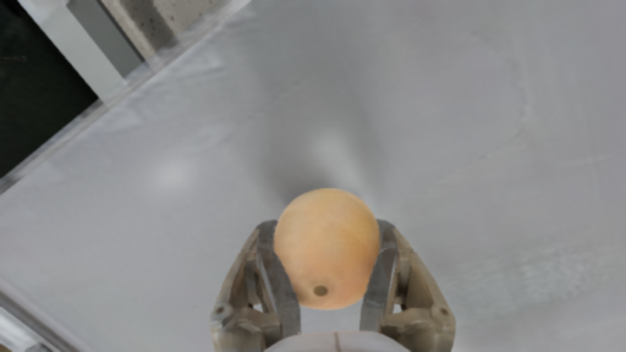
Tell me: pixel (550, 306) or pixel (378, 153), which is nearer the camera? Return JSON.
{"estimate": "pixel (378, 153)"}
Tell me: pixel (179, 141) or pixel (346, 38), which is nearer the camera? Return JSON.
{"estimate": "pixel (346, 38)"}
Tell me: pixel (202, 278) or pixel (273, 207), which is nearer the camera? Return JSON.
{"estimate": "pixel (273, 207)"}
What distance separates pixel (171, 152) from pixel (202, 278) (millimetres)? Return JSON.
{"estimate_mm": 127}
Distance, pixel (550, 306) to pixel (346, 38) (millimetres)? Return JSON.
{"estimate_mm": 285}
